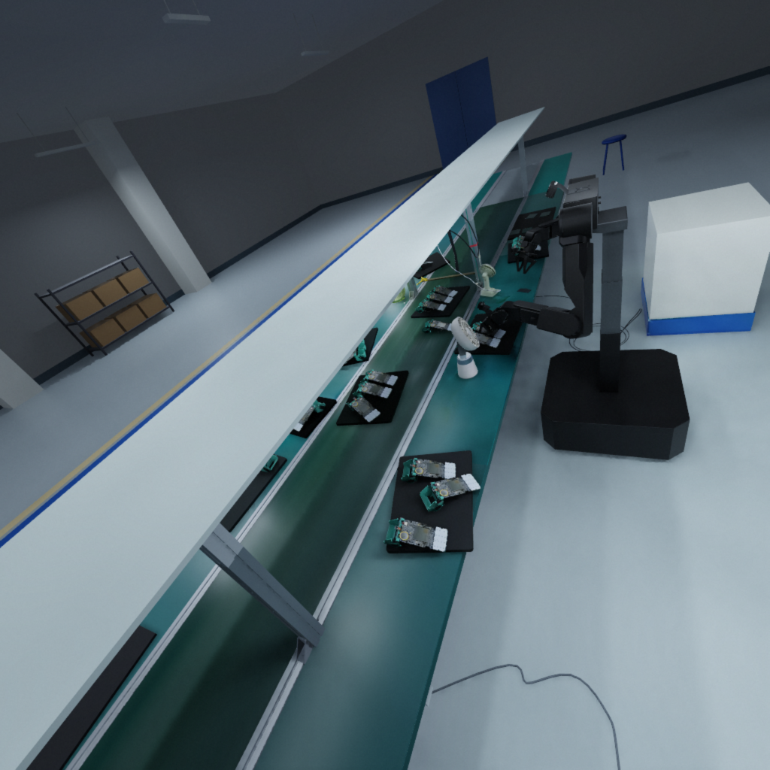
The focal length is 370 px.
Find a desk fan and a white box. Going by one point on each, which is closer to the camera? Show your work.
Desk fan: at (465, 337), depth ~ 142.3 cm
White box: at (718, 266), depth ~ 208.0 cm
Depths: 142.3 < 208.0
Closer to the camera: desk fan
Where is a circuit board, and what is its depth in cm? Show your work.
Position in the image: (447, 468)
Edge pixels: (403, 470), (455, 470)
Size in the image = 455 - 403 = 52 px
True size ~ 17.5 cm
Distance from the camera = focal length * true size / size in the image = 370 * 17.5 / 52 = 124.5 cm
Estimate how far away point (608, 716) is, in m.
1.149
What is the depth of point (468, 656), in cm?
139.4
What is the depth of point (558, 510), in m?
1.724
